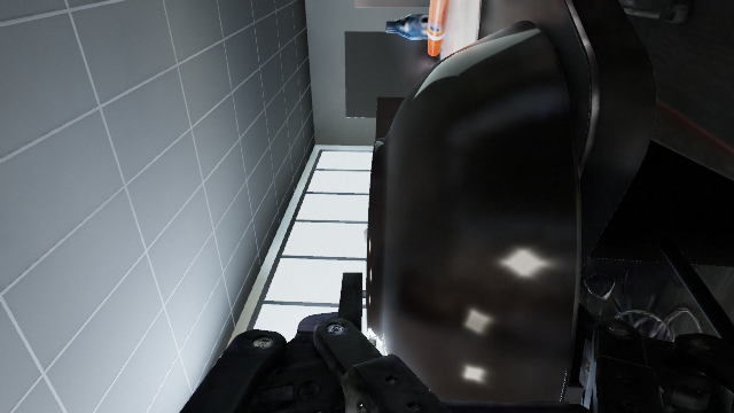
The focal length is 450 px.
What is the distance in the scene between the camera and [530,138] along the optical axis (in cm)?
13.3

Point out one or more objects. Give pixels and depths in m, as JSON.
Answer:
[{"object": "bowl", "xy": [449, 265], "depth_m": 0.138}, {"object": "orange marker", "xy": [439, 25], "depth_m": 0.379}]

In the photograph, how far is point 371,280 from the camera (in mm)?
177

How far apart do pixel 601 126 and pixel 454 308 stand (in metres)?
0.07

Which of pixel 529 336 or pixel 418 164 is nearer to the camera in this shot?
pixel 529 336

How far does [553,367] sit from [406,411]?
0.06 meters

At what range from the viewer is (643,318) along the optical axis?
4.480 feet

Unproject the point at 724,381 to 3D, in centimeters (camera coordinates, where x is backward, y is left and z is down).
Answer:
(-10.5, -8.4, 4.1)

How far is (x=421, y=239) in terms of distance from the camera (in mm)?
147

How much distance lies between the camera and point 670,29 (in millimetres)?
1277

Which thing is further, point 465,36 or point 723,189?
point 723,189

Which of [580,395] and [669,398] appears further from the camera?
[580,395]

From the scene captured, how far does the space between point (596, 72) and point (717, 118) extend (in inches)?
49.21

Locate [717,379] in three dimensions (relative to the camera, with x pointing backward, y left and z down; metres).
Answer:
(-0.107, -0.084, 0.041)

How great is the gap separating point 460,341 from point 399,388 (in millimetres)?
54

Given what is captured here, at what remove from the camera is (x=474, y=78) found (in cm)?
15.7

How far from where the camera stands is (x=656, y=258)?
0.69 m

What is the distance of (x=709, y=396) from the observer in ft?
0.38
